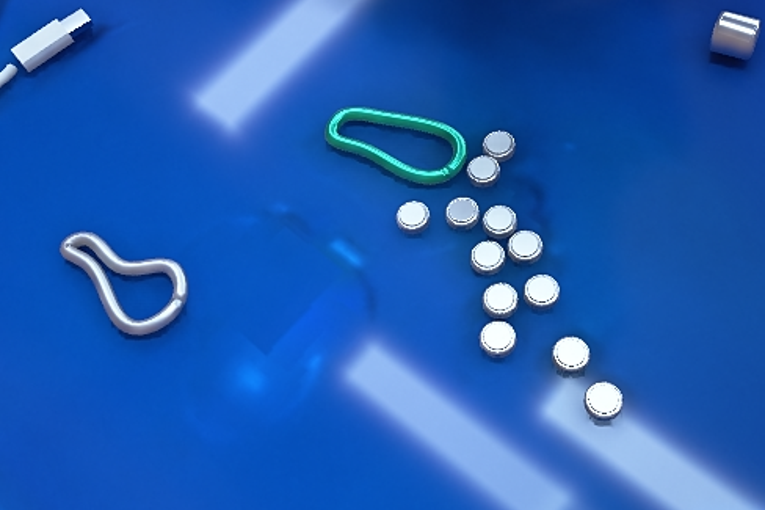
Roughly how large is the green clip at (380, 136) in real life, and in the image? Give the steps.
Real span: about 4.4 cm
Opposite edges: (329, 119), (463, 164)
Span in the image = sqrt((463 - 329)^2 + (164 - 119)^2) = 141 px
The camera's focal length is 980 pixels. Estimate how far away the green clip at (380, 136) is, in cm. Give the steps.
Distance from the camera = focal length * real span / span in the image = 980 * 4.4 / 141 = 30.6 cm
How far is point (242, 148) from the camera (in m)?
0.303
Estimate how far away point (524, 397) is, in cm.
25.1
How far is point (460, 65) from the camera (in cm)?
30.8
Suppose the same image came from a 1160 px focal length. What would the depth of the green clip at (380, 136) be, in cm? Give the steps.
Distance from the camera = focal length * real span / span in the image = 1160 * 4.4 / 141 = 36.2 cm
